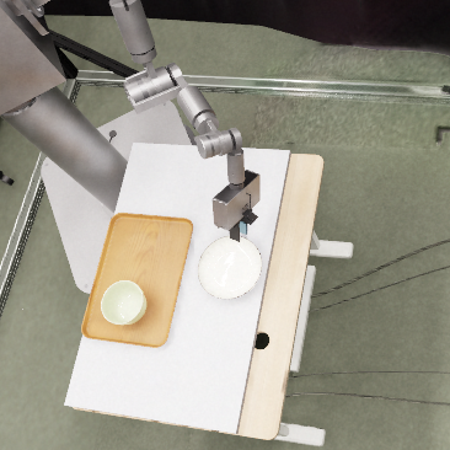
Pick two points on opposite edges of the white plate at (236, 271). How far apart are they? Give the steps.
Actual span: about 17.7 cm
Opposite edges: (197, 268), (261, 268)
Span in pixels = 261 - 197 = 64 px
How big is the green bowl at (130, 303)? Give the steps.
Actual span: about 12.0 cm
Opposite edges: (123, 280), (123, 324)
Span in pixels = 324 - 280 = 44 px
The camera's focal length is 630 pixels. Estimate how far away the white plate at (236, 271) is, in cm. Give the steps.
Depth = focal length * actual span / span in pixels = 630 * 17.7 / 64 = 174.2 cm
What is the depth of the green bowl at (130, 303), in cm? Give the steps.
Depth = focal length * actual span / span in pixels = 630 * 12.0 / 44 = 171.8 cm
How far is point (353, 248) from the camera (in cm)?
237.9
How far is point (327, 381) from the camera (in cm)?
225.4
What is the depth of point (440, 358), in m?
2.198
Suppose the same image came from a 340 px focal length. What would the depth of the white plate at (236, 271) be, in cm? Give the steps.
Depth = focal length * actual span / span in pixels = 340 * 17.7 / 64 = 94.0 cm
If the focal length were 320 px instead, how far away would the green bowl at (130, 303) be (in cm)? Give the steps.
Depth = focal length * actual span / span in pixels = 320 * 12.0 / 44 = 87.3 cm
